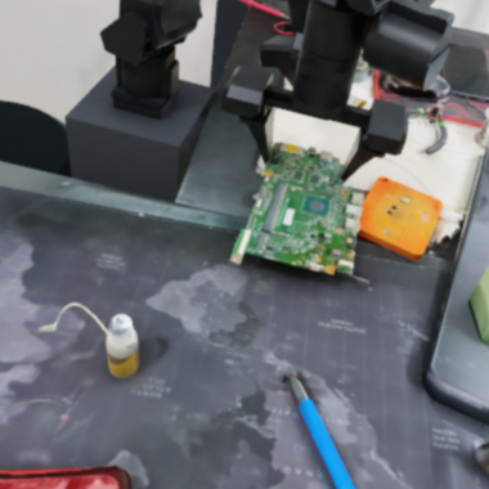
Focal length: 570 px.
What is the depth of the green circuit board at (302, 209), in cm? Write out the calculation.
Physical span ≈ 10.6 cm
Endpoints: (256, 202), (358, 219)
Apparent span = √((358 − 256)² + (219 − 202)²) = 103 px
Distance from the camera = focal length × physical span ÷ apparent span = 570 × 10.6 ÷ 103 = 58.7 cm
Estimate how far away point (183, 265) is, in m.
0.534
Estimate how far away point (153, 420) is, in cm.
42.1
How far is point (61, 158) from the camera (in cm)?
102.3
